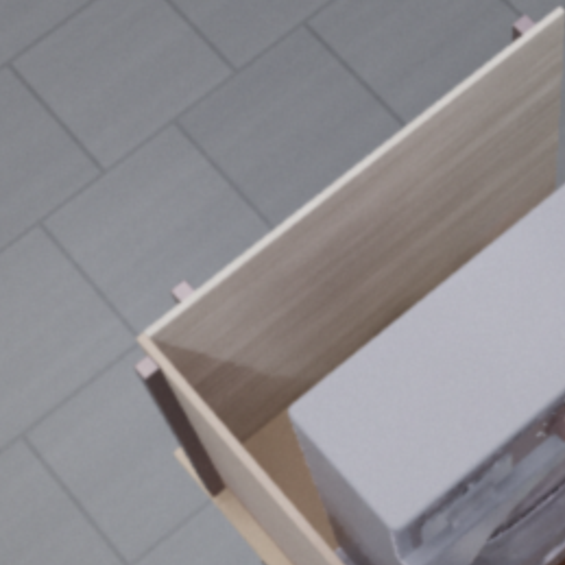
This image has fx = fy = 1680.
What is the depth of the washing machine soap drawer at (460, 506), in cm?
145.4
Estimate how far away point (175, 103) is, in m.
3.053
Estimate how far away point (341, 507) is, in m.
1.535
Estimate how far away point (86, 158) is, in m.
3.025
